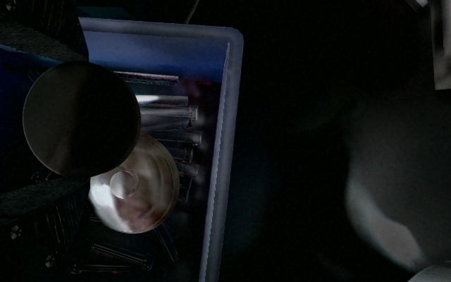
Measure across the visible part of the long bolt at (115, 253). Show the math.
Real size ≈ 4.9 cm
Edges: (93, 247), (152, 263)
Size in the image = √((152 - 93)² + (263 - 247)²) = 61 px
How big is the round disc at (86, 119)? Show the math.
Real size ≈ 5.6 cm
Edges: (22, 119), (140, 119)
Size in the image = 140 - 22 = 118 px
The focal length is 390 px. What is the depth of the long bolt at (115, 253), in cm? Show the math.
Distance from the camera = focal length · real size / size in the image = 390 · 4.9 / 61 = 31.3 cm
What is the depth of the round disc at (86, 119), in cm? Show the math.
Distance from the camera = focal length · real size / size in the image = 390 · 5.6 / 118 = 18.5 cm
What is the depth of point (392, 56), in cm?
28.8
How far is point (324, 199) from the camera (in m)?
0.297
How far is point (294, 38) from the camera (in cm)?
29.4
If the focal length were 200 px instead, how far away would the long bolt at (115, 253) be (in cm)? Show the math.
Distance from the camera = focal length · real size / size in the image = 200 · 4.9 / 61 = 16.1 cm
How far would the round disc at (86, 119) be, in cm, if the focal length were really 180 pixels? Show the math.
Distance from the camera = focal length · real size / size in the image = 180 · 5.6 / 118 = 8.5 cm
